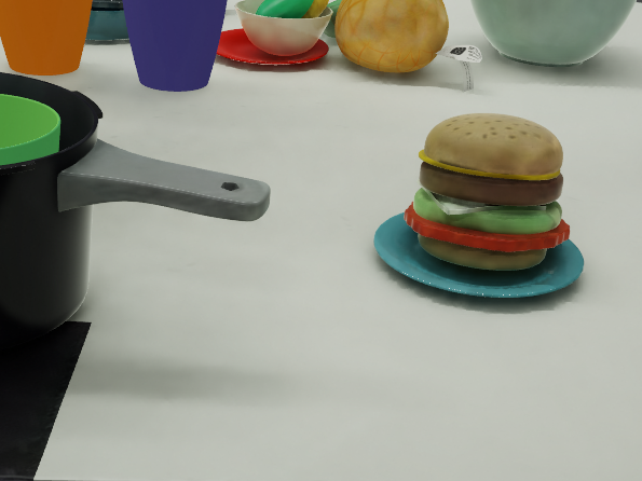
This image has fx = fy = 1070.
(1) Report the point-to-point distance between the blue cup seen at [160, 13] and the orange cup seen at [51, 37]. Report lengths in inches.
Solution: 3.5
(2) Guess how far the black saucepan seen at [17, 262] is from the lens. Report lengths in inches.
Solution: 15.8
(3) From the camera, how far is the orange cup seen at [51, 37]? Report lengths in inches.
Solution: 30.0
(4) Estimate the true distance between the large pale green bowl seen at [547, 24] and the black saucepan seen at [17, 262]. Report lengths in inches.
Solution: 22.9
